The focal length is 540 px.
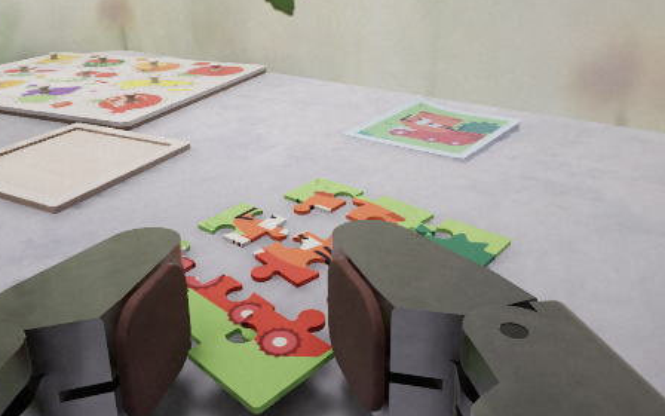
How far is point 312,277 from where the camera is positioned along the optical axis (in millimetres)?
207

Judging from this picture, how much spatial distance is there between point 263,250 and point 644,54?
12.46 inches

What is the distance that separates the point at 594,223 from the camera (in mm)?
255

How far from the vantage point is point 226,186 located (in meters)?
0.289

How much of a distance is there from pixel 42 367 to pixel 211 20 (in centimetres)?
57.4

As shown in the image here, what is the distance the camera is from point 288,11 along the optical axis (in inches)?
21.56

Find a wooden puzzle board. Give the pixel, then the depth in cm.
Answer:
(66,183), 28.4 cm

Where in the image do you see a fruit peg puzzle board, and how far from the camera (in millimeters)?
(69, 112), 395 millimeters

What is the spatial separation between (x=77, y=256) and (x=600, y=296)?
0.176m

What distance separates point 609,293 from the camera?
0.206 metres

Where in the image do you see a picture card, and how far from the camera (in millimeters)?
(441,125), 383 millimeters

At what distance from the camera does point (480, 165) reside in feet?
1.044

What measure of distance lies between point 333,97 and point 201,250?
0.267 m

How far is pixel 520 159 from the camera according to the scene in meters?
0.327

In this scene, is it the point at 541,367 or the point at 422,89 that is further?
the point at 422,89

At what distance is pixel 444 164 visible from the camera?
1.050 ft

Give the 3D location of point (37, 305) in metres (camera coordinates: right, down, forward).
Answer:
(-0.062, 0.020, 0.109)

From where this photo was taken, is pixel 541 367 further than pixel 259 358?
No

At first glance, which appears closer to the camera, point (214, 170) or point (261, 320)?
point (261, 320)

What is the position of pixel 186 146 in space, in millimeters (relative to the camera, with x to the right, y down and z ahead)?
(-95, -40, 336)
